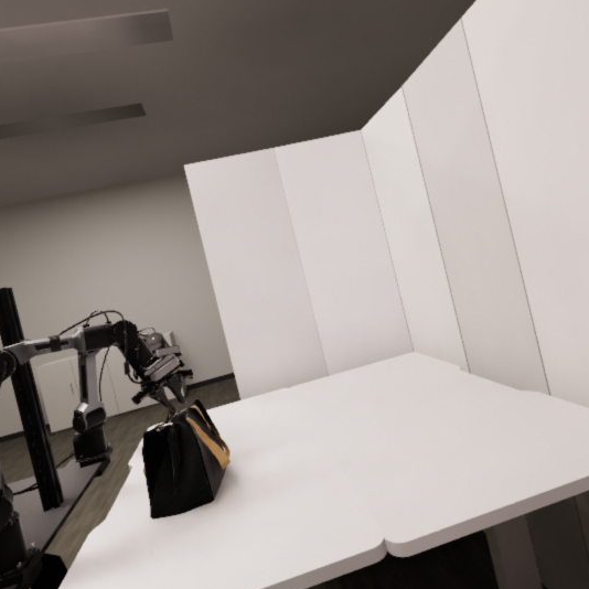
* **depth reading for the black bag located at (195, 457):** 103.3 cm.
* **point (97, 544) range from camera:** 97.5 cm.
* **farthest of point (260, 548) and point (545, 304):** Point (545, 304).
